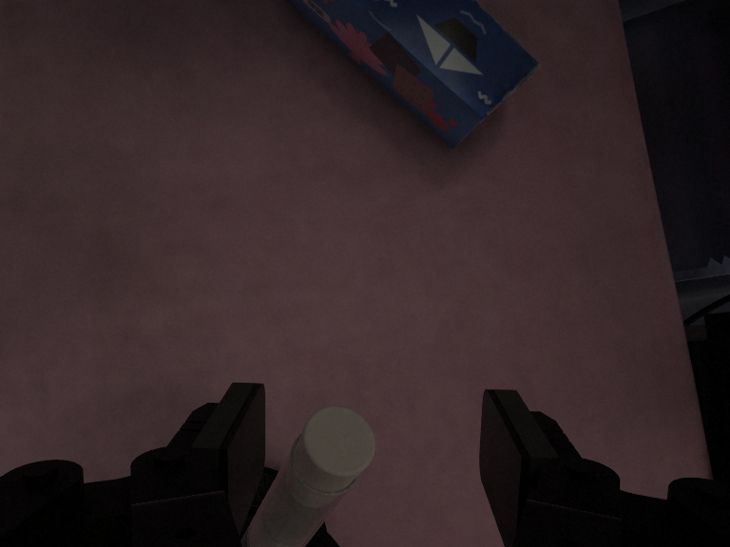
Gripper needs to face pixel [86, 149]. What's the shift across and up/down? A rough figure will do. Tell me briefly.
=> Roughly 15 cm to the left and 6 cm up.
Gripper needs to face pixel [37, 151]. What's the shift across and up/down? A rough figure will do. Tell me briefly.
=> Roughly 17 cm to the left and 6 cm up.
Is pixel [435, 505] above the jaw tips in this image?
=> No.
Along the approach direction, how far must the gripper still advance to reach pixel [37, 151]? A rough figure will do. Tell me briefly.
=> 20 cm more.
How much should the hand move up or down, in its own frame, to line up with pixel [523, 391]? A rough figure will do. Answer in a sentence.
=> The gripper's vertical error to pixel [523, 391], expressed in its own frame, is 7 cm down.
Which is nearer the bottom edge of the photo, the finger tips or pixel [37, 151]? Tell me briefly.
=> The finger tips are nearer the bottom of the photo than pixel [37, 151].
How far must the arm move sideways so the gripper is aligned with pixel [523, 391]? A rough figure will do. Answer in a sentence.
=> My estimate is 8 cm to the right.
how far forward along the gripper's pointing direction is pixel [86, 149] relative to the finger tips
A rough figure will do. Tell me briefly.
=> 21 cm or so.
